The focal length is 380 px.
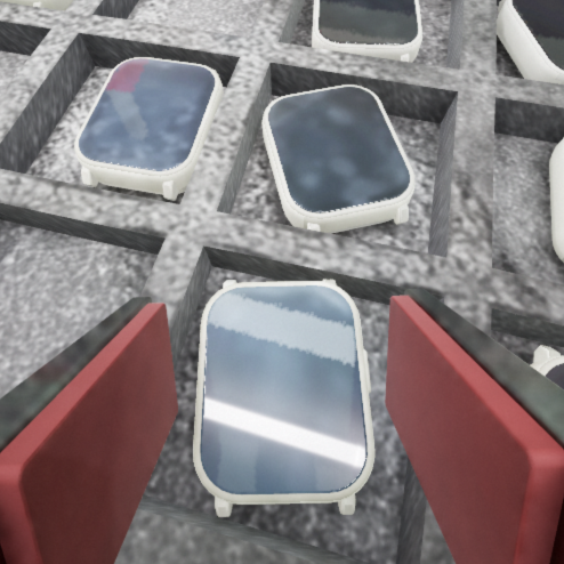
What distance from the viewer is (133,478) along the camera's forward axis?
5.3cm

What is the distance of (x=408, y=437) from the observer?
62mm

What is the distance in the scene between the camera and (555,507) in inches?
1.26

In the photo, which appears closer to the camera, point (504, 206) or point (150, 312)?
point (150, 312)

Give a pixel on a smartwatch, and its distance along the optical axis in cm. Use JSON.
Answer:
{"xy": [308, 347], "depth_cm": 8.7}

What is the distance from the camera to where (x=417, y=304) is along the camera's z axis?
6.5 cm

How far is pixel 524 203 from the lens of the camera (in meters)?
0.116

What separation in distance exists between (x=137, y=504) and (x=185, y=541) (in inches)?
0.95

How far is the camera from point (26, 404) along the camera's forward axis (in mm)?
38

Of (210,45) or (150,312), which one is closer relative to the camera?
(150,312)

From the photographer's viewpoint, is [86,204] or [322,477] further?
[86,204]

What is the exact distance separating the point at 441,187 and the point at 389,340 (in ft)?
0.201

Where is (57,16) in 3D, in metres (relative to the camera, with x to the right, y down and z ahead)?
(-0.080, -0.094, 0.134)

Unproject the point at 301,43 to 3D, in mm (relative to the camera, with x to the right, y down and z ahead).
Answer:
(8, -92, 146)

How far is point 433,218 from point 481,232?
0.017m

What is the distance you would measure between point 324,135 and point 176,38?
0.214 ft

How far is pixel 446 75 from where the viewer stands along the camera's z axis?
0.120 m

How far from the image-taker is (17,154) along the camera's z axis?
118 millimetres
